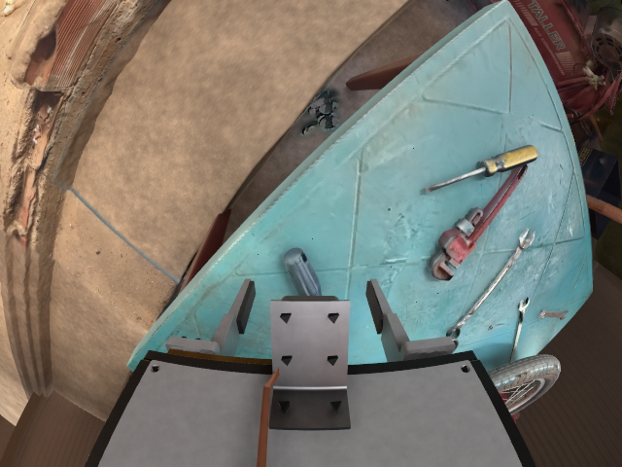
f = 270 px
> Tell me the distance between the camera and the blue handled screwdriver at (296, 259). I need it in metres. Tell me briefly.
It's 0.246 meters away.
> Which has the lower depth value, the red pipe wrench at (463, 237) or the wheel at (507, 375)? Tell me briefly.
The red pipe wrench is nearer the lens.
> Which is the more distant of the yellow black screwdriver at (512, 159) and the silver combination wrench at (524, 242)? Tell me briefly.
the silver combination wrench
> Is the surface at (493, 399) less than 0.05 meters away from where the picture was taken?
No
